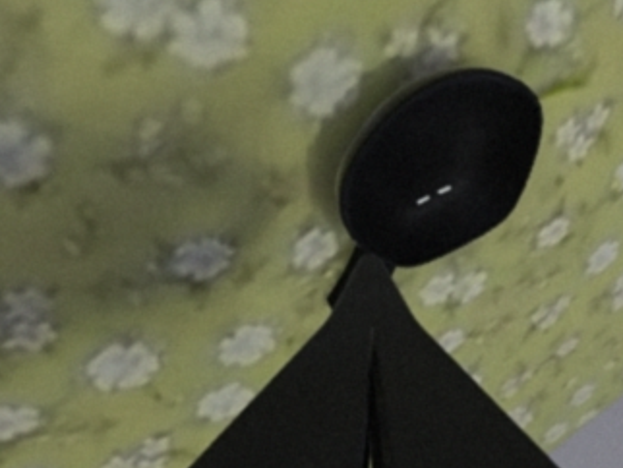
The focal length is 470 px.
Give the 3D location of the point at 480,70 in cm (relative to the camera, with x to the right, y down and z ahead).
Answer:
(4.9, -4.6, 11.8)

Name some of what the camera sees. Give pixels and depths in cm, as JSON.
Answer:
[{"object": "black rounded container", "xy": [438, 128], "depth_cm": 15.0}]

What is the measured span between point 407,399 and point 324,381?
0.037ft

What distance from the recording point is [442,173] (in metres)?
0.162

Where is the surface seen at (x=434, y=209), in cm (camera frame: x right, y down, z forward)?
(5.0, -1.0, 16.9)

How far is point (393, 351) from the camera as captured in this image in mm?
70

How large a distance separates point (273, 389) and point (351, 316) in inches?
0.88

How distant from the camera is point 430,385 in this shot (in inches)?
2.41

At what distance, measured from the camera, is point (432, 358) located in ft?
0.220

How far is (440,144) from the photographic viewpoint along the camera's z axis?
15.4cm

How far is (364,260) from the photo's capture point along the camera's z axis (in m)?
0.107

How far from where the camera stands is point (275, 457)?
5.2cm

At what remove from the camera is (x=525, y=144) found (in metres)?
0.146
